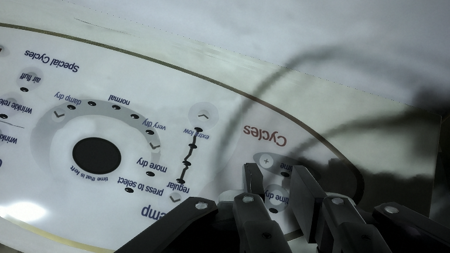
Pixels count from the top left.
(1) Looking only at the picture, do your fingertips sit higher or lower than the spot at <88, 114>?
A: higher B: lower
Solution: B
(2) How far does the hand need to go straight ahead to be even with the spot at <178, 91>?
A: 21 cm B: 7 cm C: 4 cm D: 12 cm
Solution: B
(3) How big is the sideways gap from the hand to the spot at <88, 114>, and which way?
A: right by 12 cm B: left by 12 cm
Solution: B
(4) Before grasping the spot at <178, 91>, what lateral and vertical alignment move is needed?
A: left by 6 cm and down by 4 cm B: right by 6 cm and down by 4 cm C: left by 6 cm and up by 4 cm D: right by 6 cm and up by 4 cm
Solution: C
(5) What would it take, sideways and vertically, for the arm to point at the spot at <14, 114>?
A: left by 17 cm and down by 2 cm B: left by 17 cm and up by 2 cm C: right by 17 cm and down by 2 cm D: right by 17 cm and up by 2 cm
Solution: B
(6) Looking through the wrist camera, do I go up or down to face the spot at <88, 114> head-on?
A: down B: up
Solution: B
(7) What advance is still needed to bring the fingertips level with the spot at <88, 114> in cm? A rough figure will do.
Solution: 6 cm
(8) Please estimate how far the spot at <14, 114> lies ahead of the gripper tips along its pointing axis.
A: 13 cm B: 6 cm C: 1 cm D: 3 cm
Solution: B
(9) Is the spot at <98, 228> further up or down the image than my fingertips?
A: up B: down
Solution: B
